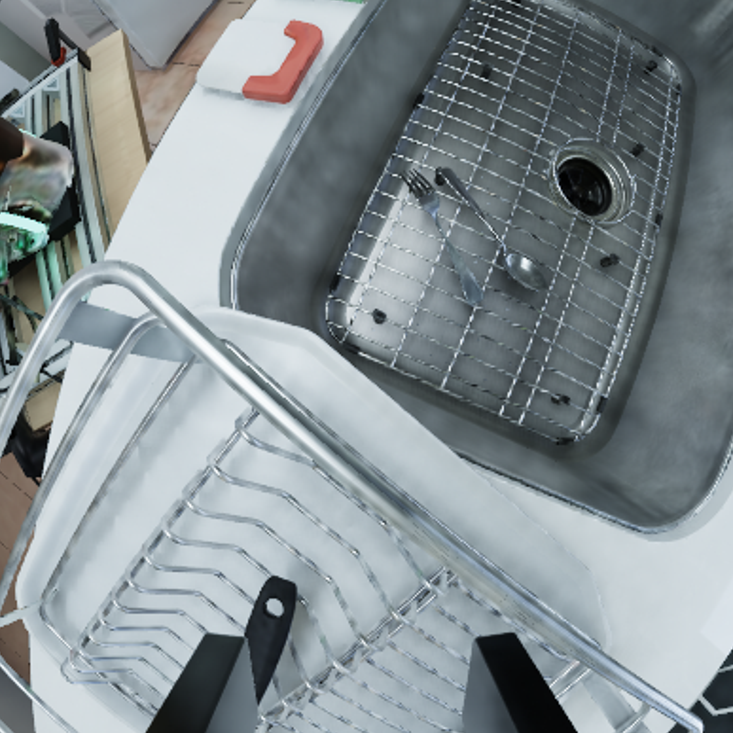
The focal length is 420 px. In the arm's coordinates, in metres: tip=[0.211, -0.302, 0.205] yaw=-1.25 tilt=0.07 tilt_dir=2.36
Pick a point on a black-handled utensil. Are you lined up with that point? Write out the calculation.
Black-handled utensil: at (264, 658)
Spot straight below the gripper: (378, 455)
Offset right in the image ≈ -0.060 m
Offset up in the image ≈ -0.108 m
Image right, in the arm's axes = (cos(yaw), sin(yaw)) = (cos(-1.25), sin(-1.25)) = (0.315, -0.949)
Image up, in the arm's axes = (-sin(yaw), cos(yaw)) = (0.949, 0.315)
Move = offset right × image right + offset up × image up = -0.060 × (0.315, -0.949) + (-0.108) × (0.949, 0.315) = (-0.121, 0.023) m
Target = tip + move = (0.211, -0.302) + (-0.121, 0.023) = (0.090, -0.279) m
Length of the move = √((-0.121)² + 0.023²) = 0.123 m
Lined up (within 0.02 m)? 0.123 ≥ 0.02, so no
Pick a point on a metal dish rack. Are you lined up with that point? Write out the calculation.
Metal dish rack: at (88, 326)
Spot straight below the gripper: (378, 455)
Offset right in the image ≈ -0.111 m
Offset up in the image ≈ 0.069 m
Image right, in the arm's axes = (cos(yaw), sin(yaw)) = (cos(-1.25), sin(-1.25)) = (0.315, -0.949)
Image up, in the arm's axes = (-sin(yaw), cos(yaw)) = (0.949, 0.315)
Move = offset right × image right + offset up × image up = -0.111 × (0.315, -0.949) + 0.069 × (0.949, 0.315) = (0.031, 0.127) m
Target = tip + move = (0.211, -0.302) + (0.031, 0.127) = (0.242, -0.175) m
Length of the move = √(0.031² + 0.127²) = 0.131 m
Lined up (within 0.02 m)? 0.131 ≥ 0.02, so no
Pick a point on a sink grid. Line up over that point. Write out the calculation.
Sink grid: at (377, 315)
Spot straight below the gripper: (378, 455)
Offset right in the image ≈ -0.004 m
Offset up in the image ≈ 0.106 m
Image right, in the arm's axes = (cos(yaw), sin(yaw)) = (cos(-1.25), sin(-1.25)) = (0.315, -0.949)
Image up, in the arm's axes = (-sin(yaw), cos(yaw)) = (0.949, 0.315)
Move = offset right × image right + offset up × image up = -0.004 × (0.315, -0.949) + 0.106 × (0.949, 0.315) = (0.099, 0.037) m
Target = tip + move = (0.211, -0.302) + (0.099, 0.037) = (0.310, -0.265) m
Length of the move = √(0.099² + 0.037²) = 0.106 m
Already lined up (within 0.02 m)? 0.106 ≥ 0.02, so no
